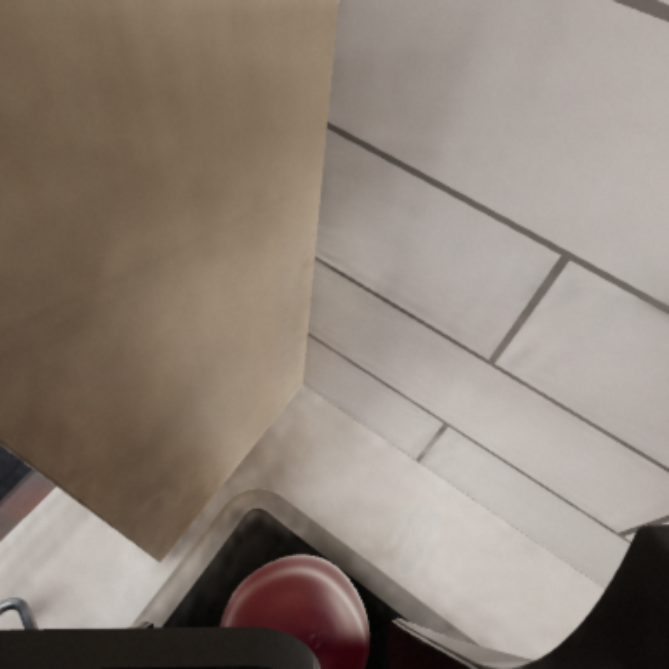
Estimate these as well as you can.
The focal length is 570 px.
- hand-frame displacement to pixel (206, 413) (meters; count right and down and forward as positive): (-0.015, -0.061, 0.009)
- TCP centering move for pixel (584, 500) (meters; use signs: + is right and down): (0.078, -0.037)
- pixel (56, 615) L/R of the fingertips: left
